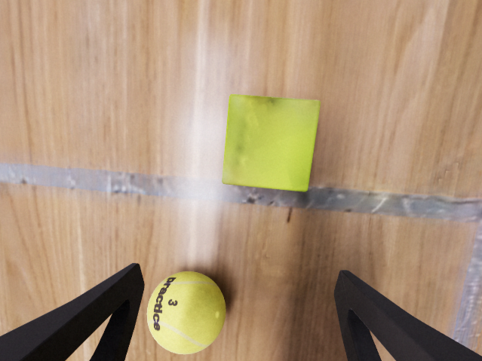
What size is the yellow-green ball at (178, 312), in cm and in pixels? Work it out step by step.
Physical size ≈ 6.0 cm
Edges: (147, 312), (225, 312)
Size in pixels = 225 - 147 = 78 px
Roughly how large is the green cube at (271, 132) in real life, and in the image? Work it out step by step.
Physical size ≈ 5.6 cm
Edges: (266, 188), (275, 97)
Size in pixels = √((275 - 266)² + (188 - 97)²) = 91 px
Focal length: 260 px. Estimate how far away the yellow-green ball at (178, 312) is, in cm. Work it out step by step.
Distance from the camera = focal length × physical size / size in pixels = 260 × 6.0 / 78 = 20.0 cm
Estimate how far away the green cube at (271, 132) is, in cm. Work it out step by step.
Distance from the camera = focal length × physical size / size in pixels = 260 × 5.6 / 91 = 16.0 cm
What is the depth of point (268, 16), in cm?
20.2
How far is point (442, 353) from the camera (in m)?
0.057
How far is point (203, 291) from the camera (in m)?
0.200
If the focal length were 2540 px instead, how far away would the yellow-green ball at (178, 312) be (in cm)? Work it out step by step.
Distance from the camera = focal length × physical size / size in pixels = 2540 × 6.0 / 78 = 195.4 cm
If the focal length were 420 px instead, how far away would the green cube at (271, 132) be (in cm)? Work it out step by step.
Distance from the camera = focal length × physical size / size in pixels = 420 × 5.6 / 91 = 25.8 cm
